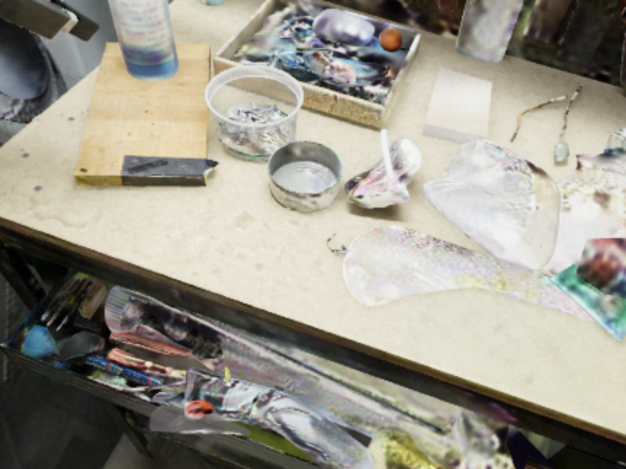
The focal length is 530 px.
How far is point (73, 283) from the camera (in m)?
0.712
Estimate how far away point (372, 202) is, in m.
0.613
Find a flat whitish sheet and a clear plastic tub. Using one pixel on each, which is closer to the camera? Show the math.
Flat whitish sheet: at (388, 253), depth ≈ 59.5 cm
Clear plastic tub: at (276, 92), depth ≈ 69.4 cm
Compare the depths: 59.5 < 69.4
Closer to the camera: flat whitish sheet
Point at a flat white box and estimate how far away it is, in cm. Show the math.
Location: (466, 108)
Edge pixels: (429, 100), (489, 115)
Size in pixels = sqrt((489 - 429)^2 + (115 - 100)^2) = 62 px
Real size ≈ 8.6 cm
Distance = focal length * real size / size in pixels = 530 * 8.6 / 62 = 73.5 cm
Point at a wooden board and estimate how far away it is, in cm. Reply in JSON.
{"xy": [121, 150], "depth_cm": 61.6}
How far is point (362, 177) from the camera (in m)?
0.636
